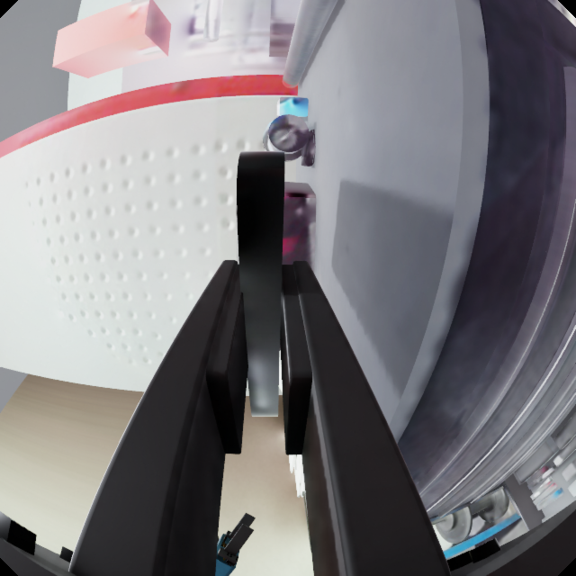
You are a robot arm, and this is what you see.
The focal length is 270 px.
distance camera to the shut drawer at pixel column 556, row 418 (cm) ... 20.0
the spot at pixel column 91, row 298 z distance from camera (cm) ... 56.5
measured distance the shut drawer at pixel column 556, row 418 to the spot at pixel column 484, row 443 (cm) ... 17.7
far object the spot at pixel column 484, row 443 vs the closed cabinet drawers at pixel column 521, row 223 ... spot at pixel column 484, row 443
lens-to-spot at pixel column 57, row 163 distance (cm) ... 41.1
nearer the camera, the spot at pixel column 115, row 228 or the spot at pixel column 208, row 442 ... spot at pixel column 208, row 442
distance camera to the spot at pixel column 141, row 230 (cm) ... 50.9
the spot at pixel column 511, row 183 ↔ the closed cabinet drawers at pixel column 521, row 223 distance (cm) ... 1.8
